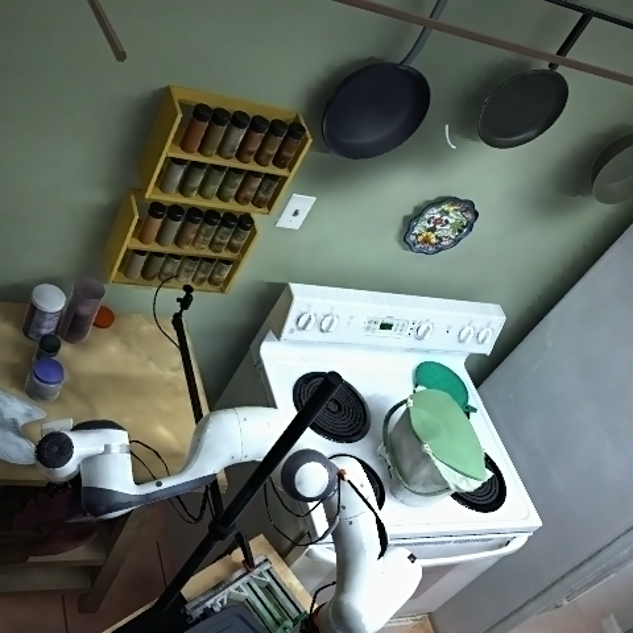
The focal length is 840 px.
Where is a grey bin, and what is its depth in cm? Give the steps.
Pixel: (426, 425)
Endpoints: (402, 399), (449, 495)
Size in the image = √((449 − 402)² + (495 − 399)²) = 107 px
Real size ≈ 28.7 cm
Depth = focal length × real size ÷ size in the image = 840 × 28.7 ÷ 107 = 225.3 cm
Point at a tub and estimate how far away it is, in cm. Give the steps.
Pixel: (37, 381)
Endpoints: (36, 400), (53, 358)
Size in the image = √((53 − 36)² + (400 − 358)²) = 45 px
Real size ≈ 10.8 cm
Depth = focal length × real size ÷ size in the image = 840 × 10.8 ÷ 45 = 201.6 cm
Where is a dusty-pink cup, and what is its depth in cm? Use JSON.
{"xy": [85, 311], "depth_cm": 208.6}
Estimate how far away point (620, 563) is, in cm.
243.2
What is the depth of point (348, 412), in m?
2.43
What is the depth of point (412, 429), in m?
2.14
